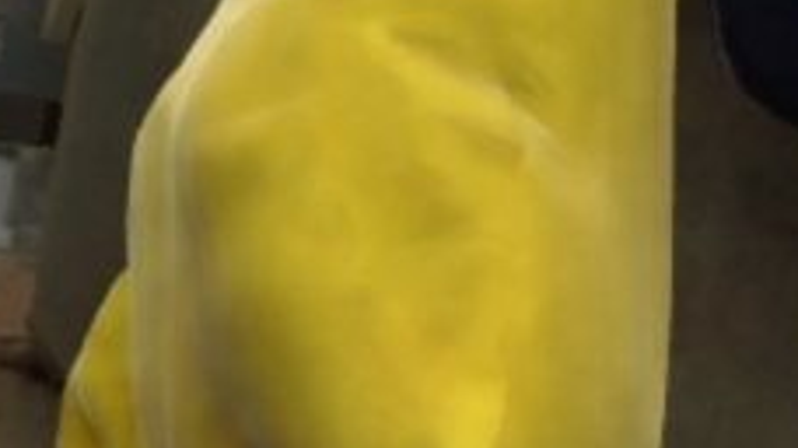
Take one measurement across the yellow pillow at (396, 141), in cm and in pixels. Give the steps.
Real span ≈ 13.4 cm
Endpoints: (143, 123), (671, 161)
Span in pixels = sqrt((671 - 143)^2 + (161 - 123)^2) = 529 px
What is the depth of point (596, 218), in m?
0.19
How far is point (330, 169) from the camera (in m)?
0.16
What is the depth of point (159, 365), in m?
0.22
